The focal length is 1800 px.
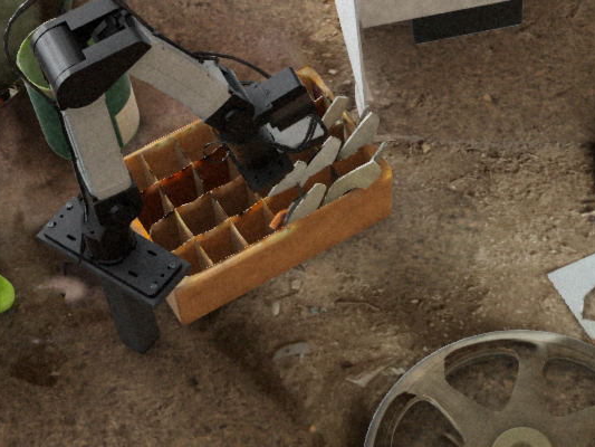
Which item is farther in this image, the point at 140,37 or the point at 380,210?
the point at 380,210

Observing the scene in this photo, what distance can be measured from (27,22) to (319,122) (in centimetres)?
68.8

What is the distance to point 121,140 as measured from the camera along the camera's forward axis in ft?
9.262

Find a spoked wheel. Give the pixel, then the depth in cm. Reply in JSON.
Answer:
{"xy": [487, 426], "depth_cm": 243.2}

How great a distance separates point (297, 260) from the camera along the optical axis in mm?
2666

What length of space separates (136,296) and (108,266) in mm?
58

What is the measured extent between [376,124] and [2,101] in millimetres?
658

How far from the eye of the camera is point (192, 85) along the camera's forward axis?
2.230 m

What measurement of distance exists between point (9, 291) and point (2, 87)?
16.05 inches

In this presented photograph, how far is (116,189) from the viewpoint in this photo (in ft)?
7.562

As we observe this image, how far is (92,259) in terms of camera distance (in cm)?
242.3

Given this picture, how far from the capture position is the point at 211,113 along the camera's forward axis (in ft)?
7.458

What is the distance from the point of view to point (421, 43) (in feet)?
9.541

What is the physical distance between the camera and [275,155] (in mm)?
2448

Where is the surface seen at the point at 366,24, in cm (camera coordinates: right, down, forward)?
(10.9, -31.4, 283.3)

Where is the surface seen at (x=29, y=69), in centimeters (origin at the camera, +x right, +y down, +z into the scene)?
(-41.3, -23.7, 278.0)

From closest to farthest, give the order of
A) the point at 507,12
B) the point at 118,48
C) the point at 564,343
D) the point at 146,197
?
the point at 118,48 < the point at 564,343 < the point at 146,197 < the point at 507,12

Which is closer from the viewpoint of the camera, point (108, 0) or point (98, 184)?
point (108, 0)
